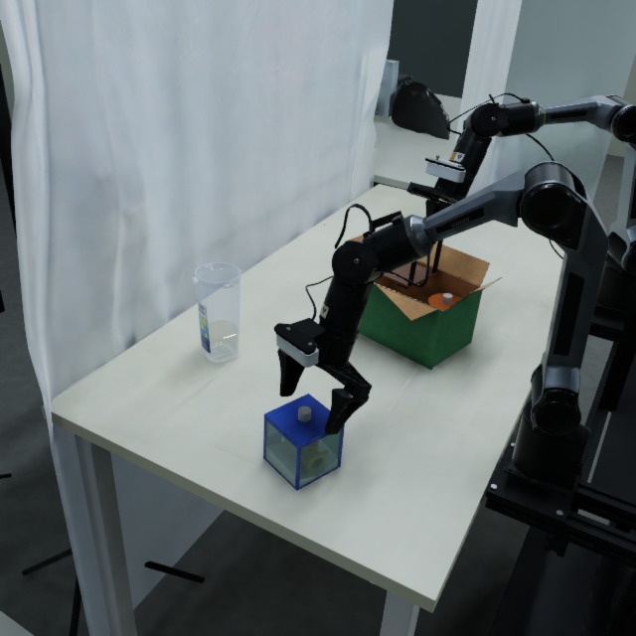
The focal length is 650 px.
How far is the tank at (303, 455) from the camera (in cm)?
98.8
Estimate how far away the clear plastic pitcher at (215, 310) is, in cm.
120.2
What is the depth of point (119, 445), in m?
0.999
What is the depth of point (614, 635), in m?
1.055
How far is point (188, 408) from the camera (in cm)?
108.3
